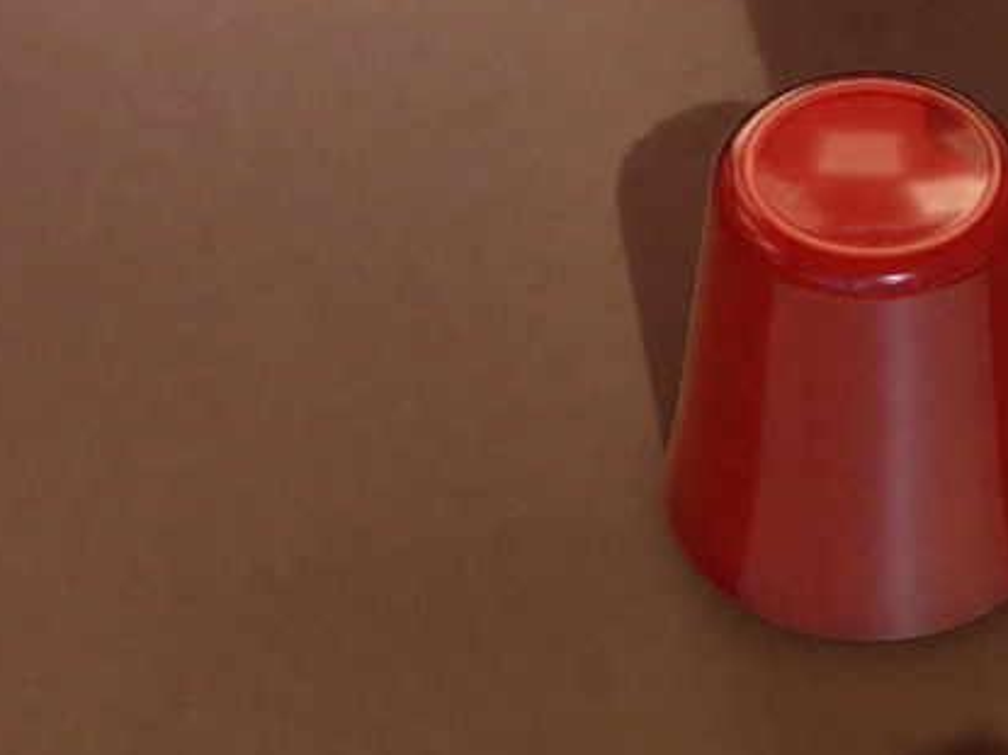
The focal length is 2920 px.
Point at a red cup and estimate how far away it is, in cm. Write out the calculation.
Location: (848, 367)
Edges: (867, 70), (867, 640)
Apparent size = 640 − 70 = 570 px
True size ≈ 10.2 cm
Depth = focal length × true size ÷ apparent size = 2920 × 10.2 ÷ 570 = 52.3 cm
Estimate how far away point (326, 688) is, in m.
0.521
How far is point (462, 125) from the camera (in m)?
0.627
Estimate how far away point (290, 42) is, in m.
0.648
